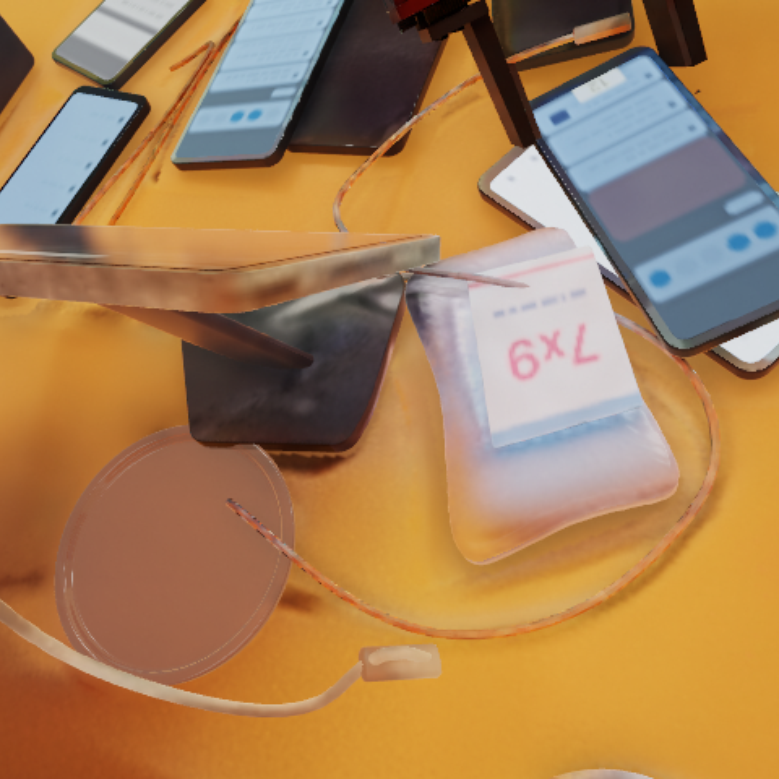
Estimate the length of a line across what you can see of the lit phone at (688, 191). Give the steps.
True size ≈ 7.2 cm
Edges: (600, 249), (745, 155)
Size in the image = √((745 - 600)² + (249 - 155)²) = 173 px
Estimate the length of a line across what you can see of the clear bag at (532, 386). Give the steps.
True size ≈ 7.9 cm
Edges: (443, 419), (626, 352)
Size in the image = √((626 - 443)² + (419 - 352)²) = 195 px
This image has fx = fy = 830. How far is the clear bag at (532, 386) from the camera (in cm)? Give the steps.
Distance = focal length · true size / size in the image = 830 · 7.9 / 195 = 33.6 cm
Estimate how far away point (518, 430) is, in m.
0.338
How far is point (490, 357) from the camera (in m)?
0.358
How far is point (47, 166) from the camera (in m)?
0.562
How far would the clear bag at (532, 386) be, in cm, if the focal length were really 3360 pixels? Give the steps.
Distance = focal length · true size / size in the image = 3360 · 7.9 / 195 = 136.1 cm
